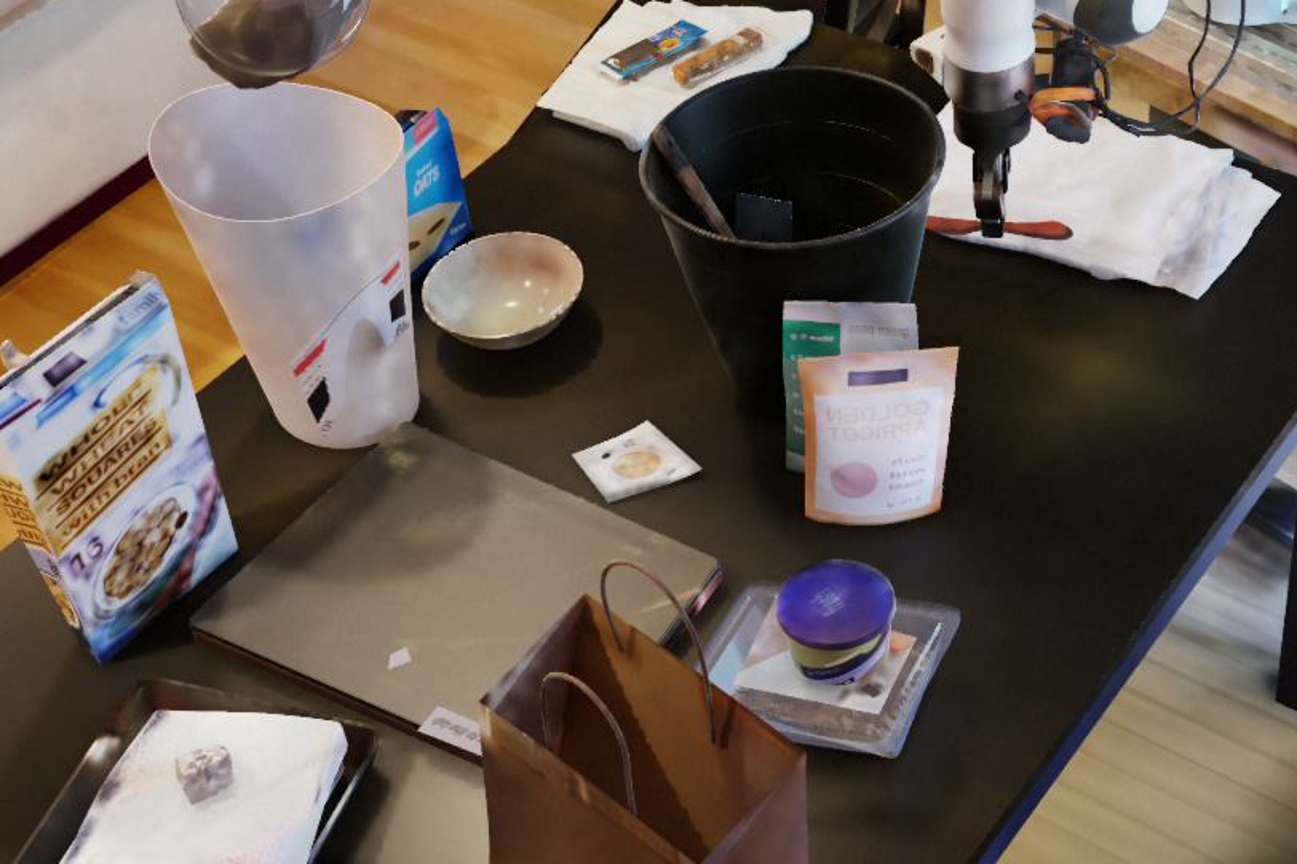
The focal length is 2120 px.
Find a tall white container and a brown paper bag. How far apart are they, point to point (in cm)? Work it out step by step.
Tall white container: pixel (307, 285), depth ≈ 191.9 cm
Brown paper bag: pixel (571, 745), depth ≈ 162.3 cm
Offset across the image ≈ 43.3 cm
Depth offset = 191.9 - 162.3 = 29.6 cm
Total distance = √(offset across the image² + depth offset²) = √(43.3² + 29.6²) = 52.5 cm
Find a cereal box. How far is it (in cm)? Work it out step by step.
Position in the image: (104, 491)
Edge pixels: (14, 524), (202, 420)
Apparent span = √((202 - 14)² + (524 - 420)²) = 215 px
Physical span ≈ 18.2 cm
Distance from the camera = focal length × physical span / apparent span = 2120 × 18.2 / 215 = 179.5 cm
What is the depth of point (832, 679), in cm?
172.1
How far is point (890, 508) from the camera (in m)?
1.93
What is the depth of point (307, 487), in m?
2.05
